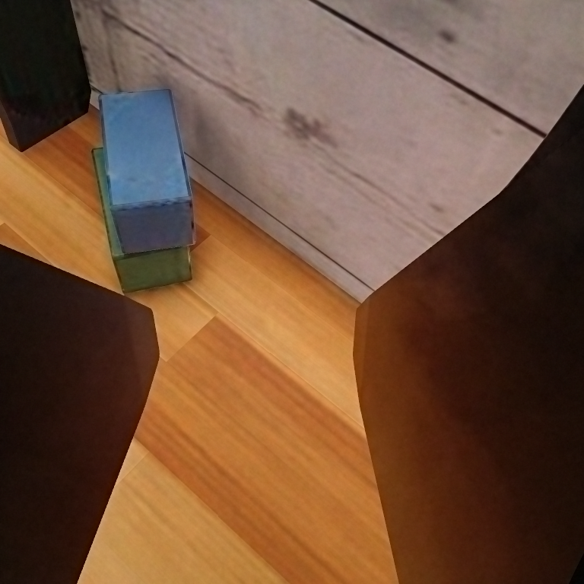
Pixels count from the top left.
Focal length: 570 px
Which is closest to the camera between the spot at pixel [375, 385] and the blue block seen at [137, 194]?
The spot at pixel [375, 385].

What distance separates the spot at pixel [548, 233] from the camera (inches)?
1.3 inches.

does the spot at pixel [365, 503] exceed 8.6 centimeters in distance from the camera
Yes.

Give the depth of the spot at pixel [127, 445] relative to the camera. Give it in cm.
9.2 centimeters.

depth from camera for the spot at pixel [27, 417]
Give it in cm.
6.0 centimeters.

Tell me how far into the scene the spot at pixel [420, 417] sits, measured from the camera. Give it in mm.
61 millimeters.

